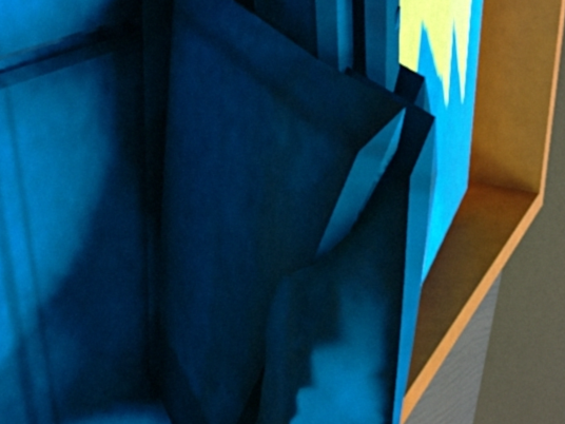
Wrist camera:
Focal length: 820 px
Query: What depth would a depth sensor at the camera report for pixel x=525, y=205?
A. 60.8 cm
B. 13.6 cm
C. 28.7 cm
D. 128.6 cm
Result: C. 28.7 cm
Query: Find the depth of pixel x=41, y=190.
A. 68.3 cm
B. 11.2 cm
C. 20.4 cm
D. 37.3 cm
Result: B. 11.2 cm
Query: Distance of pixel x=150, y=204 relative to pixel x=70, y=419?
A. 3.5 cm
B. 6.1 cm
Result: A. 3.5 cm
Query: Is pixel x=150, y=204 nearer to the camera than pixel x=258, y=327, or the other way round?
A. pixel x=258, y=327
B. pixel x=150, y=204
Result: A. pixel x=258, y=327
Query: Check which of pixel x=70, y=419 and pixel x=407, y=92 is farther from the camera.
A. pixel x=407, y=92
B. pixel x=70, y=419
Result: B. pixel x=70, y=419
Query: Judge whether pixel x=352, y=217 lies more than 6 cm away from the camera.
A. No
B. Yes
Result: B. Yes
